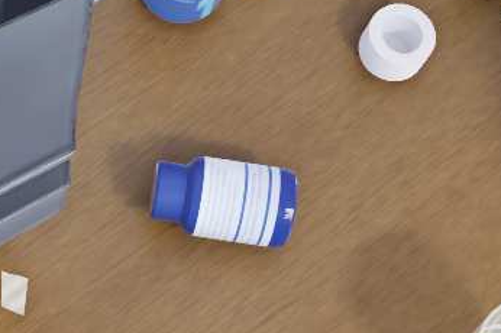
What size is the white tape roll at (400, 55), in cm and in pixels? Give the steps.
Physical size ≈ 5.9 cm
Edge pixels: (375, 75), (418, 10)
Size in the image = √((418 − 375)² + (75 − 10)²) = 78 px
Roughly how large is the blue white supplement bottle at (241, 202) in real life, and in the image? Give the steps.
Physical size ≈ 7.7 cm
Edge pixels: (187, 194), (295, 210)
Size in the image = √((295 − 187)² + (210 − 194)²) = 109 px
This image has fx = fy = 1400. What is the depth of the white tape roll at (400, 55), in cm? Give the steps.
Depth = focal length × physical size / size in the image = 1400 × 5.9 / 78 = 105.9 cm
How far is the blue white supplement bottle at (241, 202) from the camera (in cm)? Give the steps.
Depth = focal length × physical size / size in the image = 1400 × 7.7 / 109 = 98.9 cm
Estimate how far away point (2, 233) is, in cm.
86.8
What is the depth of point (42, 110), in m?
0.710
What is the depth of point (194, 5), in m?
1.052
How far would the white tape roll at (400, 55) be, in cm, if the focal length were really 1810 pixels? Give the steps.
Depth = focal length × physical size / size in the image = 1810 × 5.9 / 78 = 136.9 cm
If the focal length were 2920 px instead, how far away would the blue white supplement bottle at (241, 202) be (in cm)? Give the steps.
Depth = focal length × physical size / size in the image = 2920 × 7.7 / 109 = 206.3 cm
